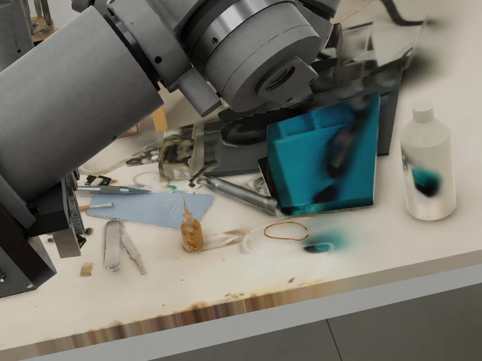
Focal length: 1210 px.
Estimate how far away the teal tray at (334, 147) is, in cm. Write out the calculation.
Real size: about 14.3 cm
Edges: (257, 163), (377, 148)
Apparent size = sqrt((377 - 257)^2 + (163 - 148)^2) = 121 px
Depth = focal length * real size / apparent size = 1210 * 14.3 / 121 = 143.0 cm
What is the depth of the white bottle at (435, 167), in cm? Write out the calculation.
Real size: about 5.3 cm
Edges: (403, 170), (453, 166)
Apparent size = sqrt((453 - 403)^2 + (170 - 166)^2) = 50 px
Depth = focal length * real size / apparent size = 1210 * 5.3 / 50 = 128.3 cm
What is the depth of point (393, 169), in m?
1.43
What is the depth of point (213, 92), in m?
0.79
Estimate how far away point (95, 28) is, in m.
0.77
